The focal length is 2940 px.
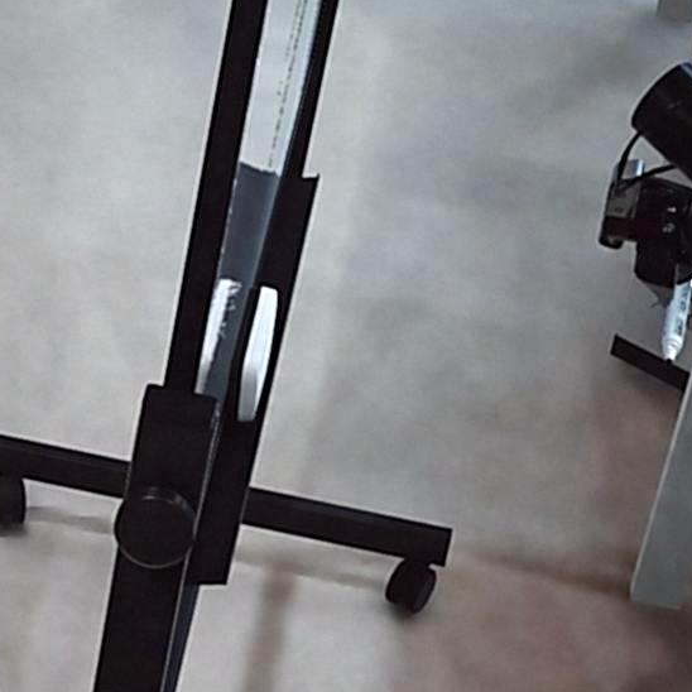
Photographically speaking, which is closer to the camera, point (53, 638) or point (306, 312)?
point (53, 638)

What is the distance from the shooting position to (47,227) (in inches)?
148.69

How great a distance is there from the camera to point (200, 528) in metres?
2.330

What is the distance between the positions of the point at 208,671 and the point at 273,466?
365mm

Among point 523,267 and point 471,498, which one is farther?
point 523,267

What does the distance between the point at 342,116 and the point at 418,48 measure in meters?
0.239

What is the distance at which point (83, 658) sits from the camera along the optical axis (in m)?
3.155

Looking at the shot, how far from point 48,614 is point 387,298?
2.516ft

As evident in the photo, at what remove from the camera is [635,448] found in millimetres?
3598

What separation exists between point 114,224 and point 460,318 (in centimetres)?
46.6

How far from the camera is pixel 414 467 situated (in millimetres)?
3502

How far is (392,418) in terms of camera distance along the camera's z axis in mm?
3571

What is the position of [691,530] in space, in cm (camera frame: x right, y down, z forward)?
(38.8, 20.8, 329.8)

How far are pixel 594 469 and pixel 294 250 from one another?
0.989 metres

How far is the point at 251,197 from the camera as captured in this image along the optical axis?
2.033 meters

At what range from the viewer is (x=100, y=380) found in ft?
11.621

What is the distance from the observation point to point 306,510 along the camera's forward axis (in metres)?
3.258

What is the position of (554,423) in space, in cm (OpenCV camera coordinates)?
(25.7, 9.6, 361.4)

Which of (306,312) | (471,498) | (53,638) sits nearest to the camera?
(53,638)

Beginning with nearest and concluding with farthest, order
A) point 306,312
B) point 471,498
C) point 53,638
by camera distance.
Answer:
point 53,638
point 471,498
point 306,312

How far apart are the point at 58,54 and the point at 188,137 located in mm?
253

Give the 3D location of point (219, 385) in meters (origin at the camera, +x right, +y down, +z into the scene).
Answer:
(-0.096, 0.030, 2.211)
